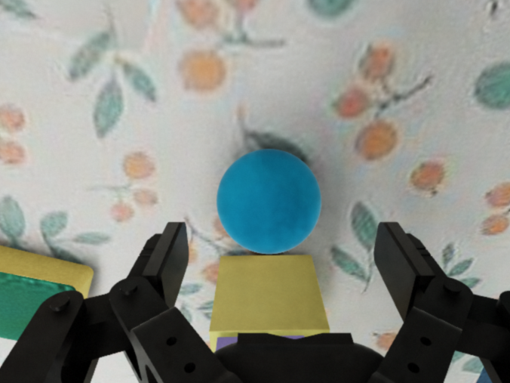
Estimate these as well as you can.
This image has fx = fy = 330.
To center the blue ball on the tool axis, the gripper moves 0.011 metres left and 0.009 metres up.
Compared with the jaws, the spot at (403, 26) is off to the right.
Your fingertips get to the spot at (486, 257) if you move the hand 0.167 metres right, 0.075 metres down and 0.078 metres forward.
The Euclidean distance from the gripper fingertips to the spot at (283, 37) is 0.112 metres.
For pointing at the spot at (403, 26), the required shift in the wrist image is up.
